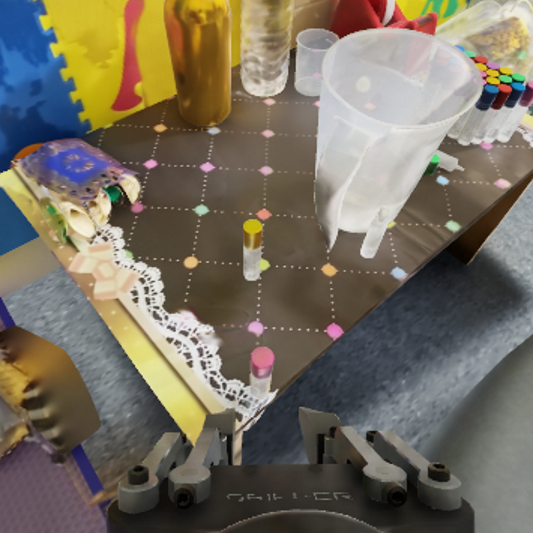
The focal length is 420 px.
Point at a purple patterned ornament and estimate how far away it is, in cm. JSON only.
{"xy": [86, 174], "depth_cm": 46.6}
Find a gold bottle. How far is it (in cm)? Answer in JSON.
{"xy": [206, 53], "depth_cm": 47.8}
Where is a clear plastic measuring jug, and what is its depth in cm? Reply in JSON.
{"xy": [377, 140], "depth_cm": 34.7}
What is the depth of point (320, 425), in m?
0.173
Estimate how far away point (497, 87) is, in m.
0.491
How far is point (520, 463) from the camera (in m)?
0.334
